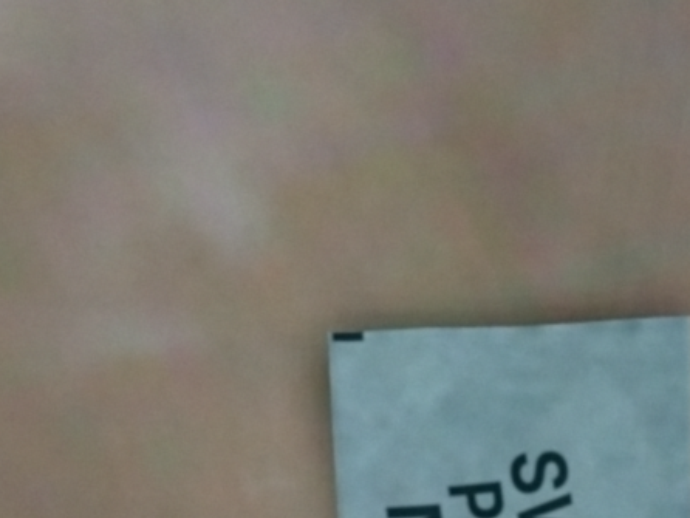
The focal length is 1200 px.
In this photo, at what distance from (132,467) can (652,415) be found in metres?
0.050

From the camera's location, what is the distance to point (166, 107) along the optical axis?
116mm

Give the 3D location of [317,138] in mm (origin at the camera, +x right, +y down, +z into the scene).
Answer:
(-3, -12, 115)

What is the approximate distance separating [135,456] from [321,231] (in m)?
0.029

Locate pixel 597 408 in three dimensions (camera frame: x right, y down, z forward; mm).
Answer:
(23, 14, 110)

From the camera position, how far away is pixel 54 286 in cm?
11.6

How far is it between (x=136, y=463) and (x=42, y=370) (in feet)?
0.043

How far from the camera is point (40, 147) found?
116mm

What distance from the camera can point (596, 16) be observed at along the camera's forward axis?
0.114 metres

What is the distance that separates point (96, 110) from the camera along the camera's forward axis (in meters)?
0.116

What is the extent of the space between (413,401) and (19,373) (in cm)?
3.9

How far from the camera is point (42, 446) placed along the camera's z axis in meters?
0.117

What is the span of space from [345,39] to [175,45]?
1.6 centimetres

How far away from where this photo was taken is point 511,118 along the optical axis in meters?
0.115

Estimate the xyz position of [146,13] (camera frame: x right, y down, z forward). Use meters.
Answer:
(-0.019, -0.024, 0.115)

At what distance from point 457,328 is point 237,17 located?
0.036m

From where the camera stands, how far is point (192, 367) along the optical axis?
0.116m

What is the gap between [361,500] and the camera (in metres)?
0.114
